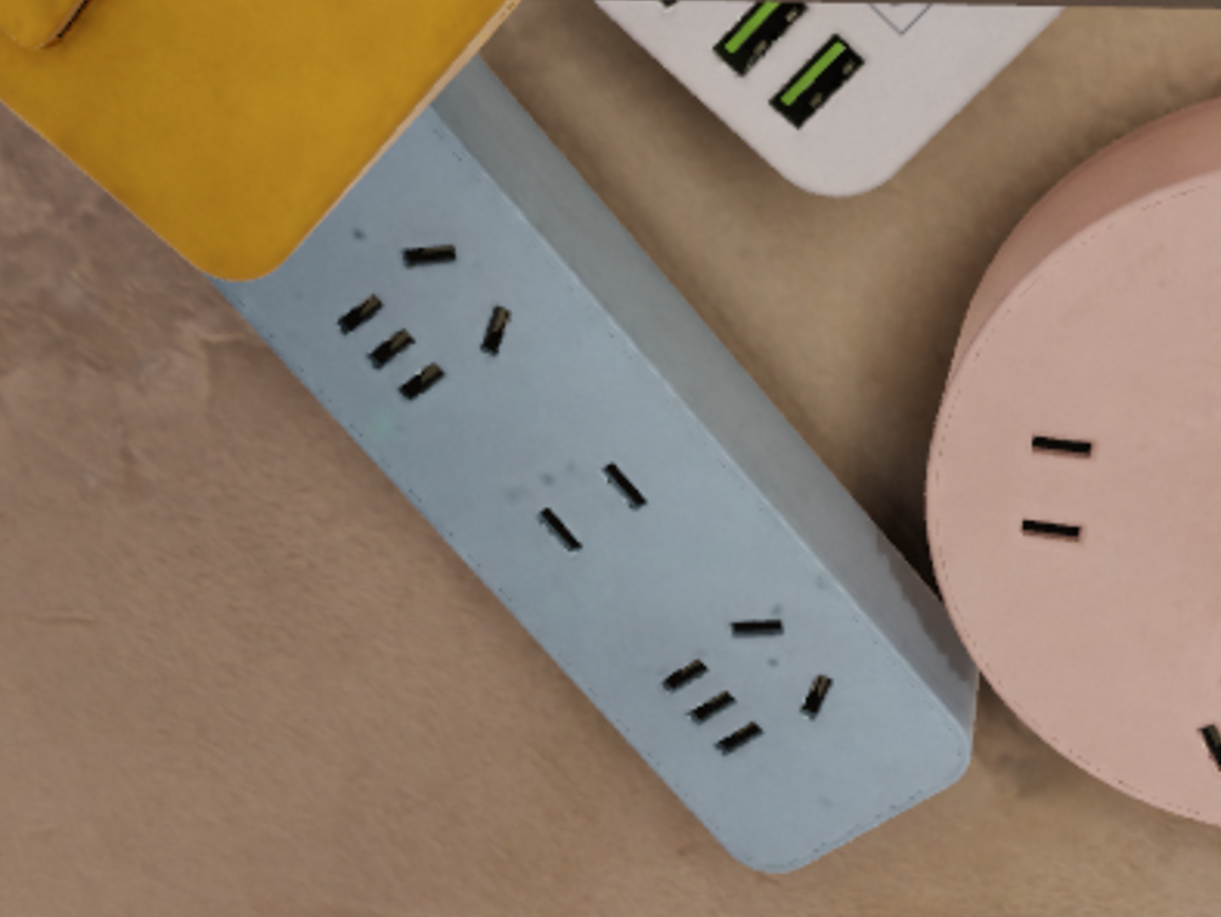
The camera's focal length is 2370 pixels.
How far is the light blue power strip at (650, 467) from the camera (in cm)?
34.7
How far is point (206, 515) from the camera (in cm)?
38.5
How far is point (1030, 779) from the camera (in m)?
0.373
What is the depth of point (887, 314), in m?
0.340
